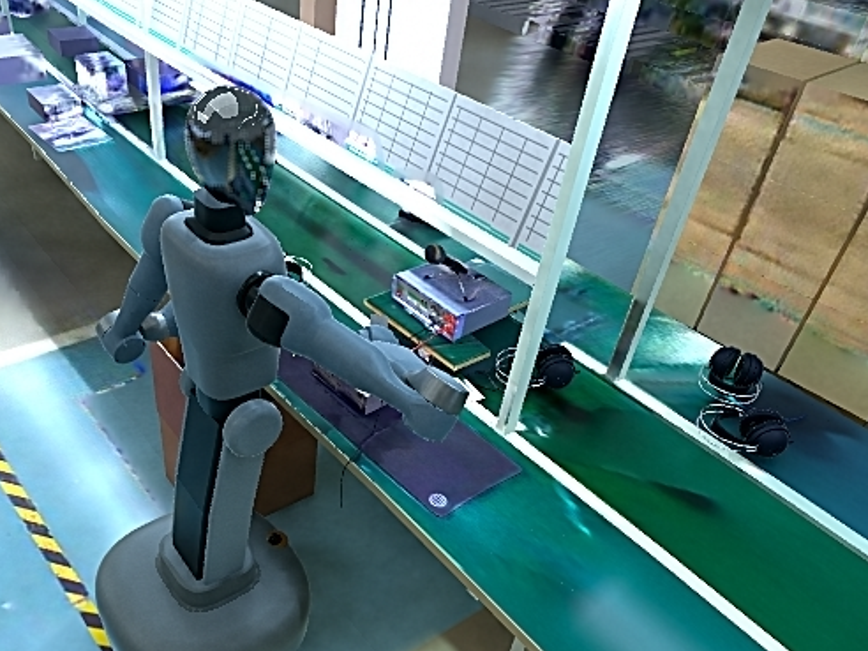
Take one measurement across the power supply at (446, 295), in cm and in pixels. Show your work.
Real size ≈ 29.6 cm
Endpoints: (405, 271), (490, 322)
Size in the image = √((490 - 405)² + (322 - 271)²) = 99 px
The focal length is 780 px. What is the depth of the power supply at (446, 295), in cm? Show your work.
Distance = focal length × real size / size in the image = 780 × 29.6 / 99 = 233.2 cm
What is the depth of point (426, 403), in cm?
136.6
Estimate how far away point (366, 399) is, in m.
2.005
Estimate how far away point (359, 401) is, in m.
2.034
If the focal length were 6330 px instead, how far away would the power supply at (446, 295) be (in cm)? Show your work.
Distance = focal length × real size / size in the image = 6330 × 29.6 / 99 = 1892.6 cm
